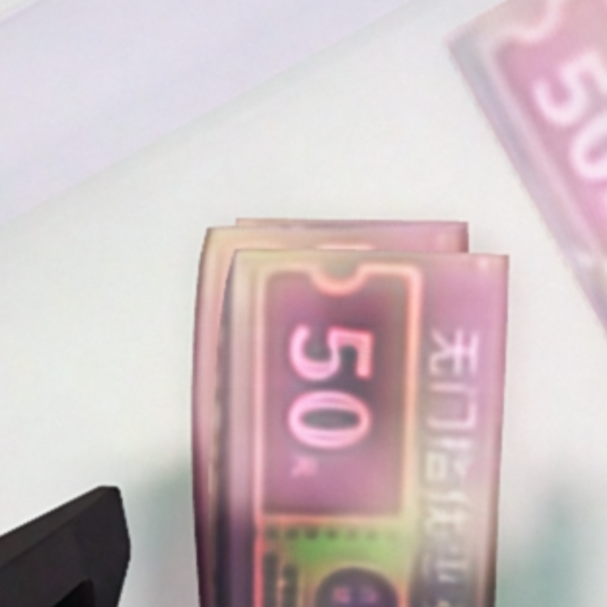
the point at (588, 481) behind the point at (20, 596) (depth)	109 millimetres.
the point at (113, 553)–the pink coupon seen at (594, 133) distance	158 millimetres.
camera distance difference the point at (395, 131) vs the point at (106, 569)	93 millimetres.
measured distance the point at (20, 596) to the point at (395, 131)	152 millimetres.
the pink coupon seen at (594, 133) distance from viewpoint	195 millimetres.
